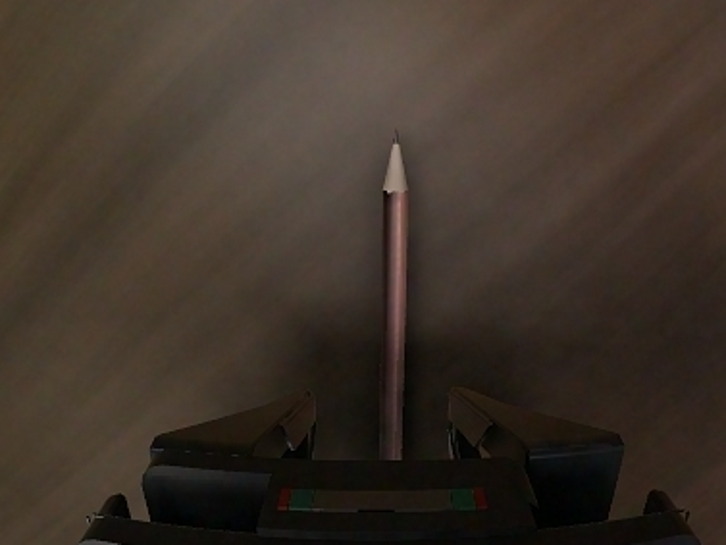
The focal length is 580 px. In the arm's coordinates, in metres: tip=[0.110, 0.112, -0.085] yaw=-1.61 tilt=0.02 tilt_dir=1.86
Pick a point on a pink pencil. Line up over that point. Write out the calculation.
Pink pencil: at (395, 334)
Going straight down, the gripper lands at: (383, 399)
Gap right in the picture ≈ 0.004 m
Gap up in the picture ≈ 0.025 m
Picture right, in the arm's axes = (cos(yaw), sin(yaw)) = (cos(-1.61), sin(-1.61)) = (-0.039, -0.999)
Picture up, in the arm's axes = (-sin(yaw), cos(yaw)) = (0.999, -0.039)
Move = gap right · picture right + gap up · picture up = 0.004 · (-0.039, -0.999) + 0.025 · (0.999, -0.039) = (0.025, -0.005) m
New position = tip + move = (0.110, 0.112) + (0.025, -0.005) = (0.135, 0.107) m
Distance to move = √(0.025² + (-0.005)²) = 0.025 m
Already lined up (within 0.02 m)? 0.025 ≥ 0.02, so no
